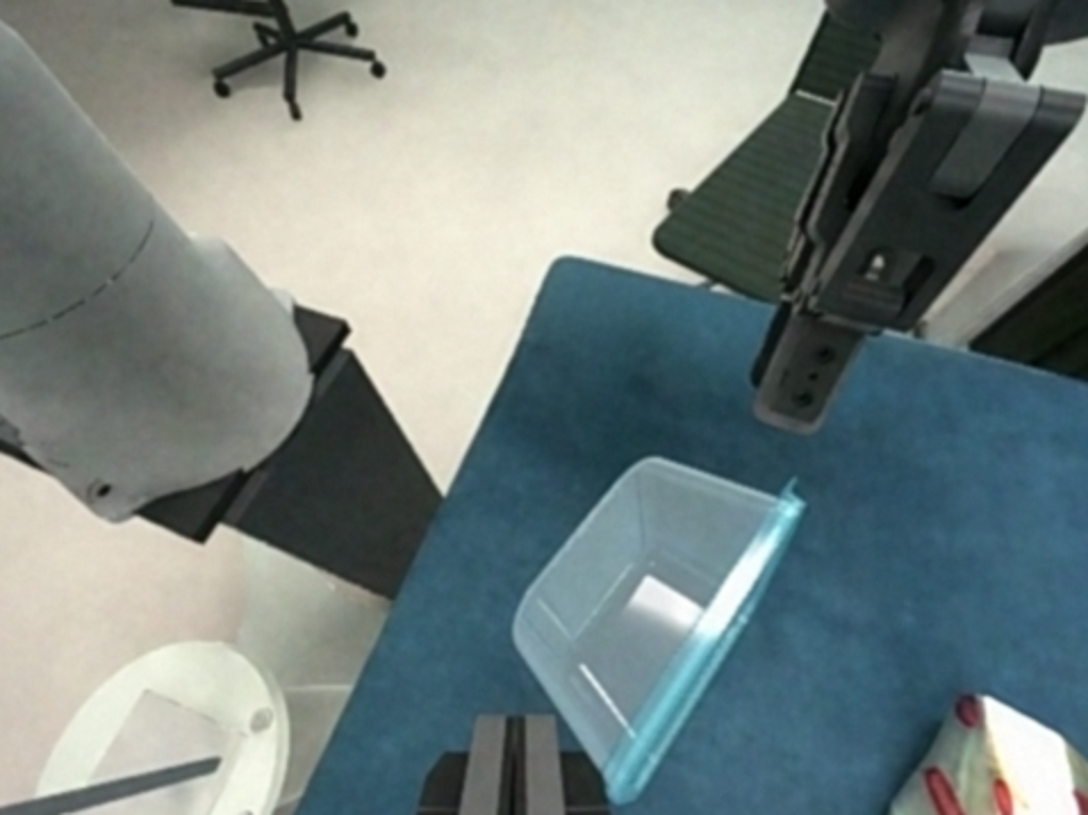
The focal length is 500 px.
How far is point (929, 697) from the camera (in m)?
0.245
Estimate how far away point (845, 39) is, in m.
0.887
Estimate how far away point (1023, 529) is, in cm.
28.3
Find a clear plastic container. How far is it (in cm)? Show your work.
Location: (665, 517)
Endpoints: (551, 698), (699, 471)
Span in the image = sqrt((699 - 551)**2 + (698 - 471)**2) = 271 px
Actual span ~ 9.0 cm
Distance = focal length * actual span / span in the image = 500 * 9.0 / 271 = 16.6 cm
